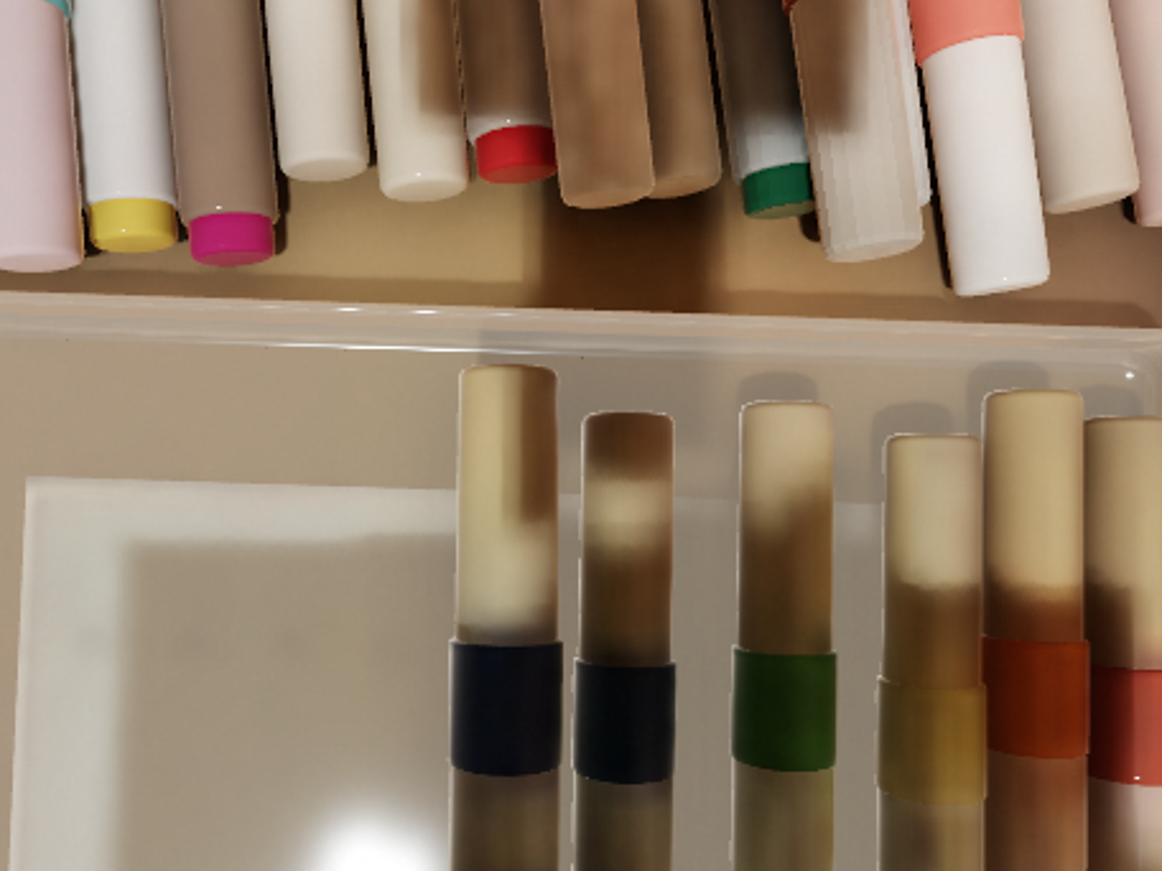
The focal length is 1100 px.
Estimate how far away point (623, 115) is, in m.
0.110
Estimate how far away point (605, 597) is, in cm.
11.3
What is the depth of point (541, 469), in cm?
10.3
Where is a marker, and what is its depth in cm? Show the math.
Pixel: (482, 739)
Edges: (448, 711), (562, 711)
Size in pixels = 562 - 448 = 114 px
Physical size ≈ 1.1 cm
Depth = focal length · physical size / size in pixels = 1100 · 1.1 / 114 = 10.6 cm
